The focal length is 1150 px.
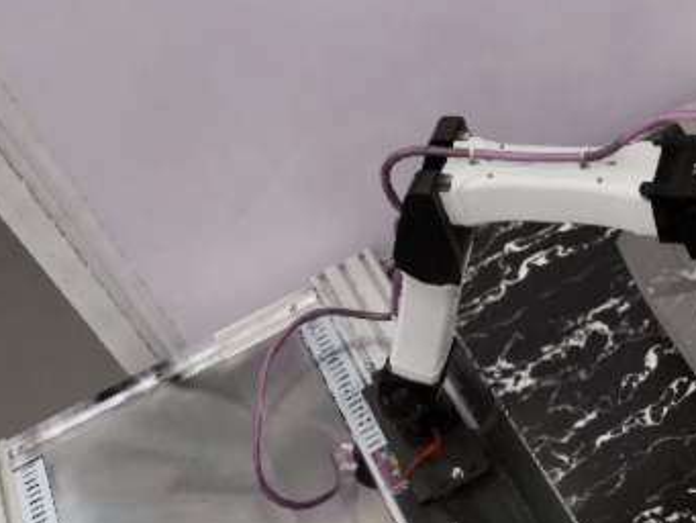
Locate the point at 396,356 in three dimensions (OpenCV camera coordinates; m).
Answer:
(0.052, 0.097, 1.181)

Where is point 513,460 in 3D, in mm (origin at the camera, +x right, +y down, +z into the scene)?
(189, 226, 1293)

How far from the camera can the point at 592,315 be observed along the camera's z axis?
1.373 meters

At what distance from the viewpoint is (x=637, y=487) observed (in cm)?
120.8

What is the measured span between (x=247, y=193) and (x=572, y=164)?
24.54 inches

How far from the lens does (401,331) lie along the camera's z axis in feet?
3.775

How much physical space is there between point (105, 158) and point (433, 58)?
404 millimetres

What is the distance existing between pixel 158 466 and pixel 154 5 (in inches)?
21.71

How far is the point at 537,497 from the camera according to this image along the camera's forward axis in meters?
1.253

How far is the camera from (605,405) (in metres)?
1.286

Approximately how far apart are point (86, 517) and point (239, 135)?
1.594 ft

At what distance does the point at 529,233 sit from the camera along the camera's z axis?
1492 millimetres

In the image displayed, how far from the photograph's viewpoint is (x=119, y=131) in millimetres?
1330

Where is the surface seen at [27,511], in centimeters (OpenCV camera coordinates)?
(-37.9, 30.1, 145.8)

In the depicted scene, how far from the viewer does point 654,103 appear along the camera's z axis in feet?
5.204

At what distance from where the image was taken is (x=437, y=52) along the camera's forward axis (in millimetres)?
1404

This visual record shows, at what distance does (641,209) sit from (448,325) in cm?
30.4
